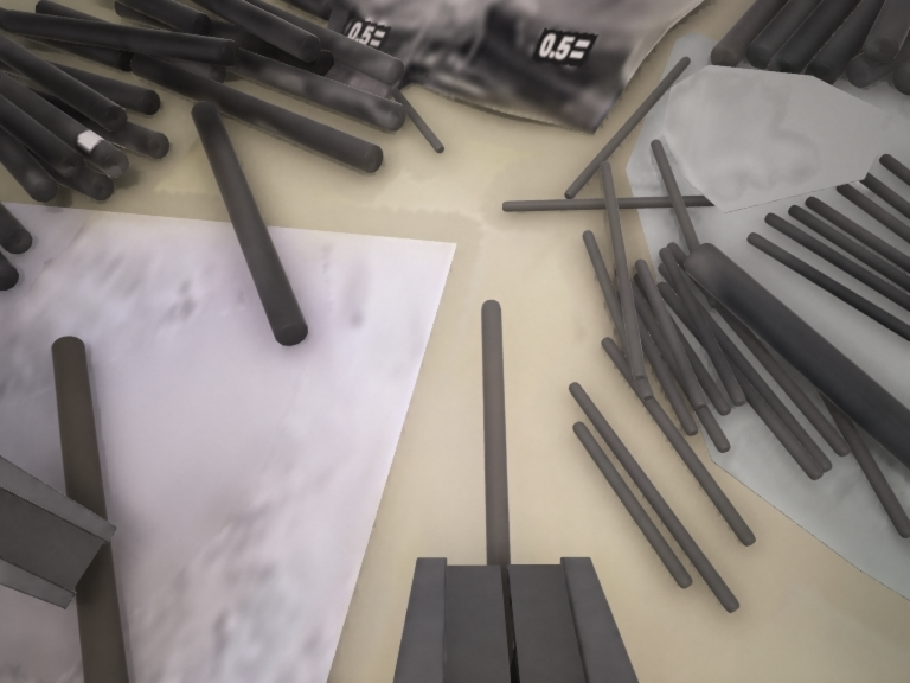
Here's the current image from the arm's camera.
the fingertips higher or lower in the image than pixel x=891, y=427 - Lower
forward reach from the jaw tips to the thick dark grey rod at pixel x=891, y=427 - 8 cm
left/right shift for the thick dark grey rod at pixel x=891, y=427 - Right by 10 cm
